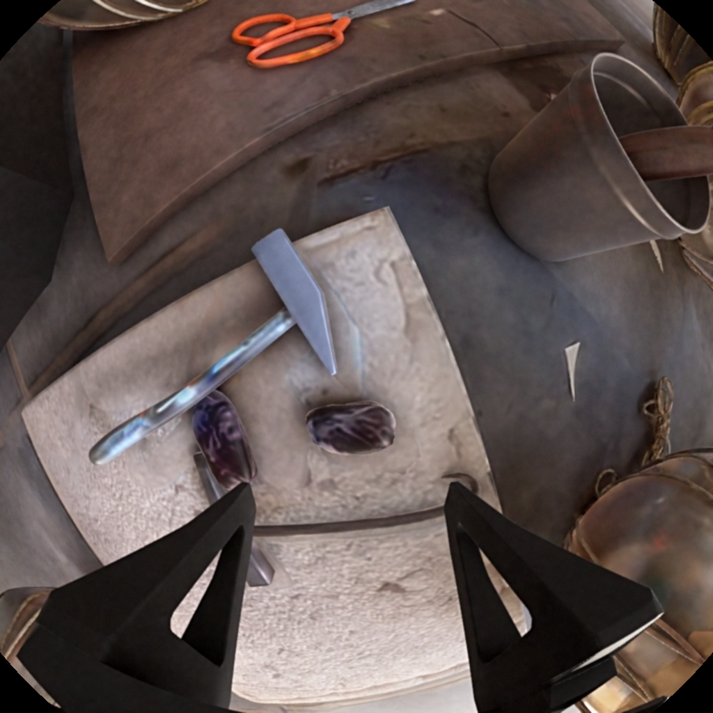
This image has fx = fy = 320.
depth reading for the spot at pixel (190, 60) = 8 inches
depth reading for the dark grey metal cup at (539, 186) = 7 inches
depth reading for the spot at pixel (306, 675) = 9 inches
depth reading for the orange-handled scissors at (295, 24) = 7 inches
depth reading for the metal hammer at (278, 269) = 7 inches
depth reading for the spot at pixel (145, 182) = 8 inches
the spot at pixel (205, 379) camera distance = 7 inches
